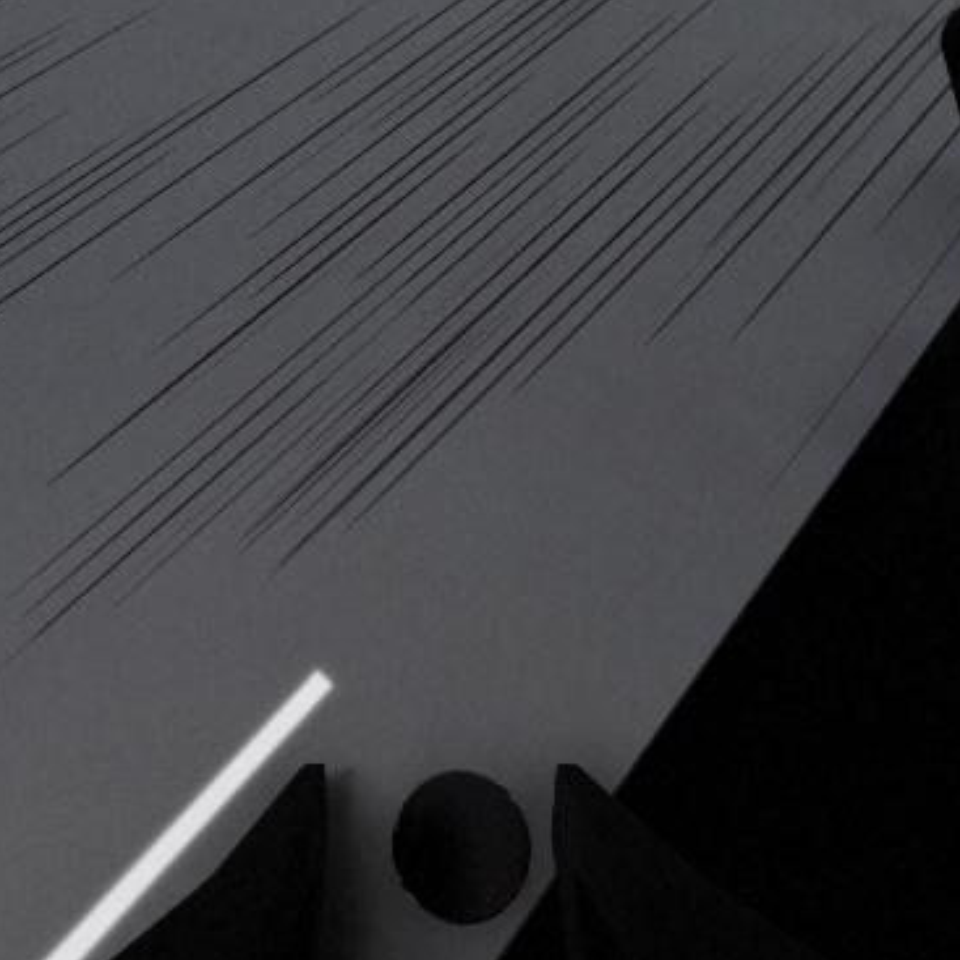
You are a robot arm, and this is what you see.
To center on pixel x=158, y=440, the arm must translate left.
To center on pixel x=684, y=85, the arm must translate right.
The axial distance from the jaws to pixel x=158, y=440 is 4.8 cm.
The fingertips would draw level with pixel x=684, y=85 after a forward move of 12.3 cm.
